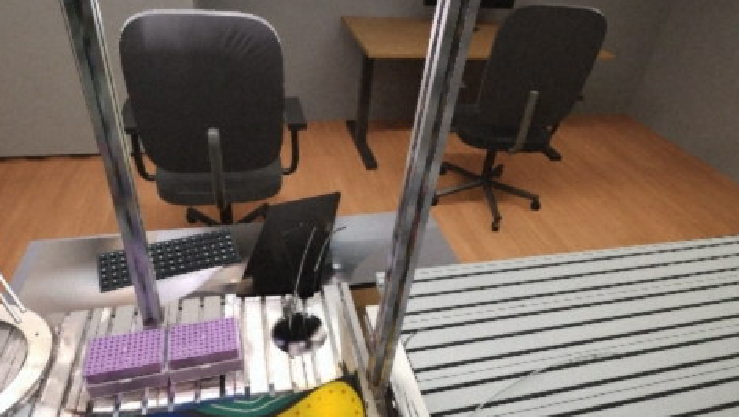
<question>Measure how far the keyboard at (x=222, y=250) and the black panel at (x=294, y=244) are from each other.</question>
<answer>About 16.6 centimeters</answer>
<question>Estimate how far from the lens the black panel at (x=294, y=244) is.</question>
<answer>About 105.9 centimeters</answer>
<question>depth from camera for the spot at (x=609, y=268)</question>
<answer>About 103.3 centimeters</answer>
<question>is the purple pipette tip box at (x=198, y=339) nearer to camera compared to the keyboard at (x=222, y=250)</question>
<answer>Yes</answer>
<question>Taking the spot at (x=120, y=156) as the reference, how far behind it is the spot at (x=236, y=18) in depth?</question>
<answer>About 64.8 centimeters</answer>
<question>In three-dimensional space, how far apart are the spot at (x=84, y=406) and the spot at (x=236, y=18)?</question>
<answer>About 102.7 centimeters</answer>
<question>Length of the straight line joining the spot at (x=120, y=156) and the spot at (x=450, y=277)?</question>
<answer>About 64.1 centimeters</answer>
<question>Distance between the spot at (x=607, y=337) and the purple pipette tip box at (x=198, y=339) please</question>
<answer>About 73.5 centimeters</answer>
